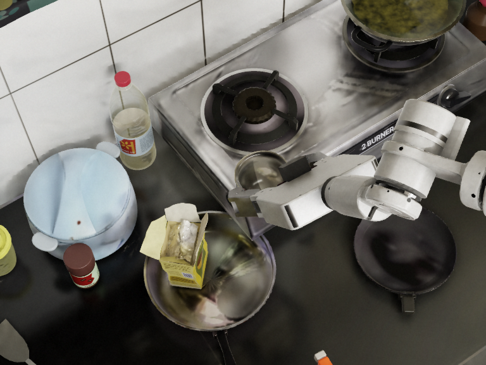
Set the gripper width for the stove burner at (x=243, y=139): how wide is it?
The stove burner at (x=243, y=139): about 0.17 meters.

